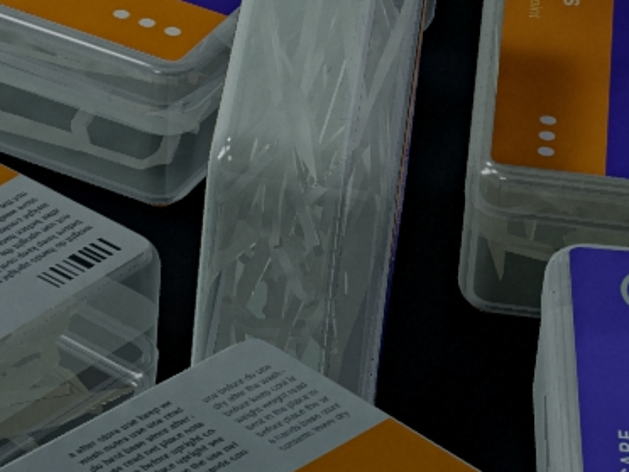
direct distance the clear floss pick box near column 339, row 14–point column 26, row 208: 59 mm.
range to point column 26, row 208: 684 mm.
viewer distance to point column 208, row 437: 637 mm.
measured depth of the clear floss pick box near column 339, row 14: 690 mm.
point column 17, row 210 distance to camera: 683 mm.
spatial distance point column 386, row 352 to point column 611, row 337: 56 mm.
